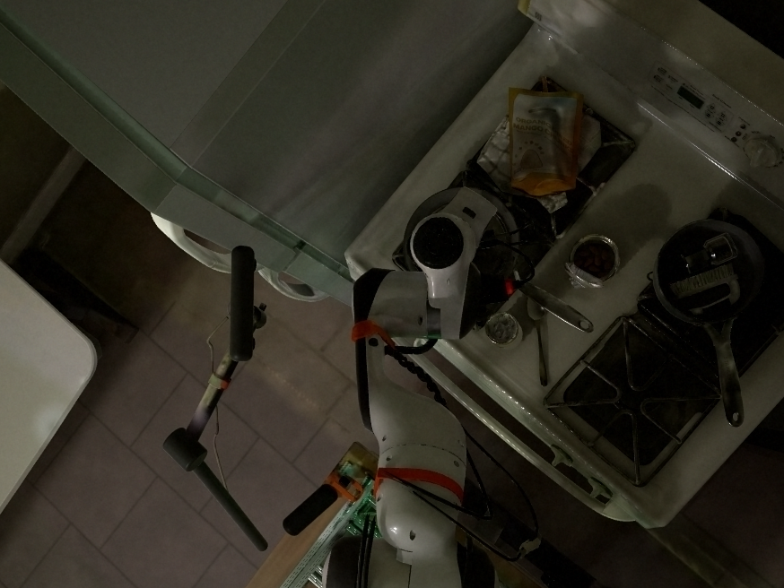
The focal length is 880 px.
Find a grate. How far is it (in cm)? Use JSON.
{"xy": [613, 419], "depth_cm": 151.0}
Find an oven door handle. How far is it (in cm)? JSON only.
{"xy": [585, 497], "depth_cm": 167.7}
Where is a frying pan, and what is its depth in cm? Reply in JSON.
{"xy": [572, 315], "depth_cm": 146.7}
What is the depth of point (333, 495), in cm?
180.1
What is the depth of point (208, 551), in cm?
266.1
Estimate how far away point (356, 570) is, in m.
1.064
